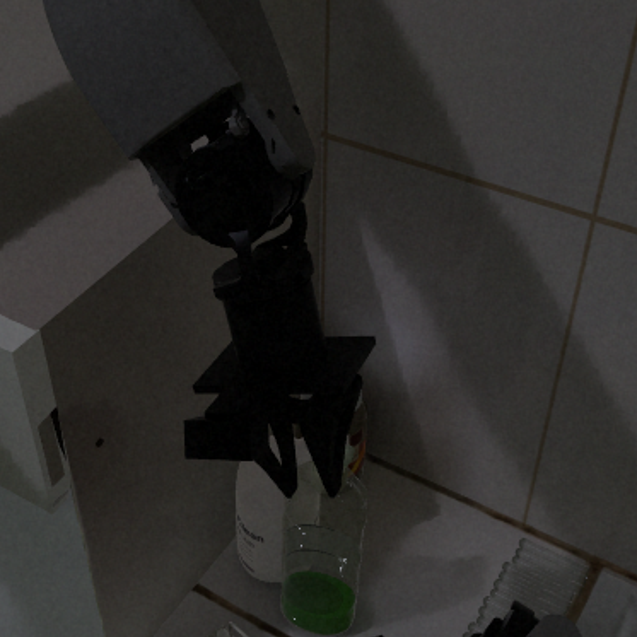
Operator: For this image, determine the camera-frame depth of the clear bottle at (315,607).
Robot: 96.1 cm.
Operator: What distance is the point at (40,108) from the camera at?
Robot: 89.5 cm.
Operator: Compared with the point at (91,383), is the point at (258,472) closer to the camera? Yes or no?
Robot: No.
